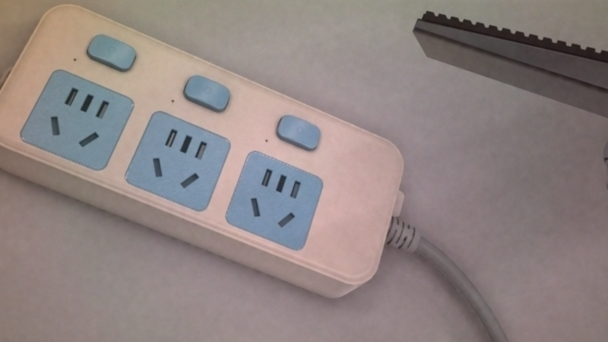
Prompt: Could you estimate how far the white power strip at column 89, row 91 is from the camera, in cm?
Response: The camera is separated from the white power strip at column 89, row 91 by 29.8 centimetres.

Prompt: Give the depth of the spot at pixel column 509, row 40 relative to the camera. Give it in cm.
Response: In this image, the depth of the spot at pixel column 509, row 40 is roughly 22.5 centimetres.

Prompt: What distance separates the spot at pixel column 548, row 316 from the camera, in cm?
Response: From the lens, the spot at pixel column 548, row 316 is about 35.9 centimetres away.

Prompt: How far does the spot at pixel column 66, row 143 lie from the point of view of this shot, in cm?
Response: The distance between the camera and the spot at pixel column 66, row 143 comes out to 28.8 centimetres.

